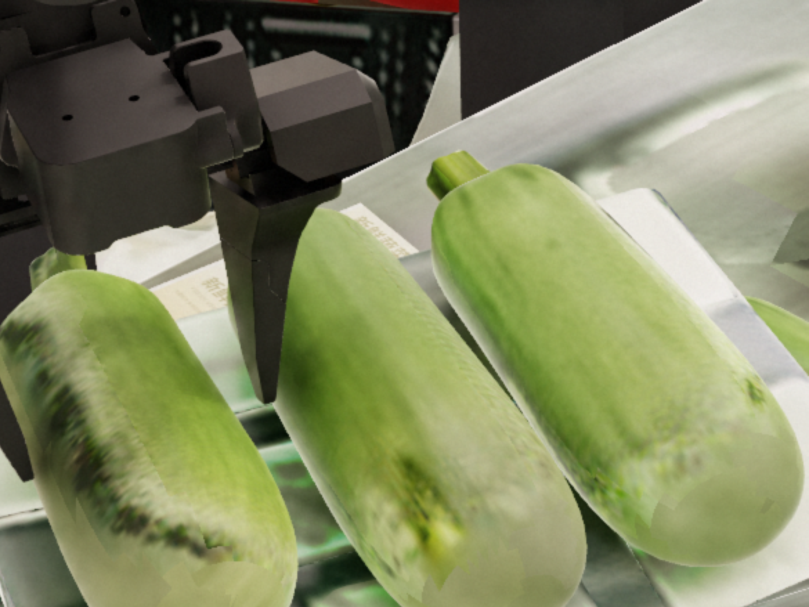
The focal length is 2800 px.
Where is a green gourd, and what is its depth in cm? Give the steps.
Position in the image: (195, 513)
Opposite edges: (44, 509), (232, 409)
Size in pixels = sqrt((232 - 44)**2 + (509 - 409)**2) = 213 px
Actual size ~ 6.6 cm
Depth = focal length * actual size / size in pixels = 2800 * 6.6 / 213 = 86.8 cm
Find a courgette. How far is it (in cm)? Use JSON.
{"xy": [617, 409], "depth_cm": 86.1}
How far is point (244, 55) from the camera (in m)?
0.794
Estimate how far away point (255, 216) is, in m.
0.858
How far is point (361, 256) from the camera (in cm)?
93.3
